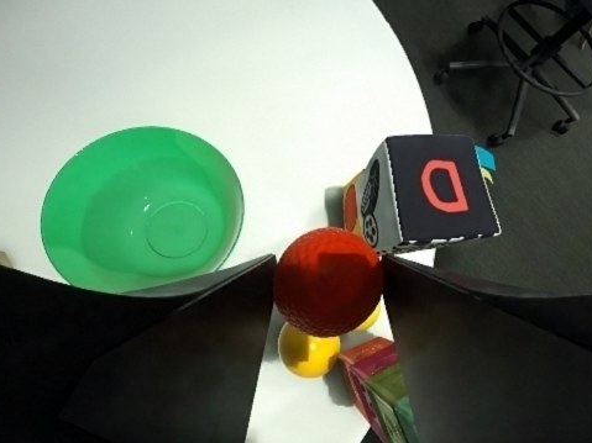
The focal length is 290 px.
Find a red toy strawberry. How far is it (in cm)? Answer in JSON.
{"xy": [334, 280], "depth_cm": 9.1}
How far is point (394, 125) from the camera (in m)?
0.404
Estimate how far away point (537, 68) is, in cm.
130.8
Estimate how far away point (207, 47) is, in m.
0.380
